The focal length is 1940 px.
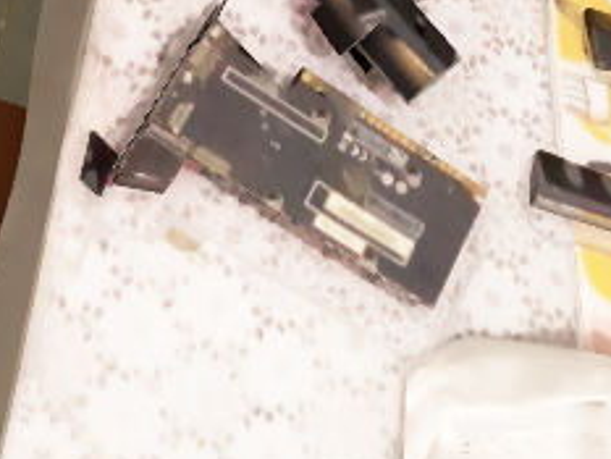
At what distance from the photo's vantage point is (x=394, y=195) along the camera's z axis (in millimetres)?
872

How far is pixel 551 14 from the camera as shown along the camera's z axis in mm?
969

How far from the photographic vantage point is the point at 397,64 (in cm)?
88.4

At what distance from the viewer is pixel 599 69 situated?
0.96 meters

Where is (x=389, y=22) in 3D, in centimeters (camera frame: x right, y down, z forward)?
(3.8, -9.4, 88.3)

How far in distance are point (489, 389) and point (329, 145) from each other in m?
0.13

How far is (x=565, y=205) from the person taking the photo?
2.996 feet

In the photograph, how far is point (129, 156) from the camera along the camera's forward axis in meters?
0.83

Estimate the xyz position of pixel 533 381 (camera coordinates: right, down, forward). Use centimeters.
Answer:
(10.1, 6.7, 86.0)

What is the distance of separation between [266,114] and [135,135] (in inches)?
2.58

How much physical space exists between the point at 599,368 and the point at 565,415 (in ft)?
0.12

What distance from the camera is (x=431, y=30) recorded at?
89.0cm

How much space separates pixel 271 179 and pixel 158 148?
5.2 cm

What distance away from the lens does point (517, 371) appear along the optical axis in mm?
860

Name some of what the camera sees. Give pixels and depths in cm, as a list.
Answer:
- black adapter (384, 24): 88.1 cm
- black bar (599, 211): 92.0 cm
- black graphics card (313, 166): 86.2 cm
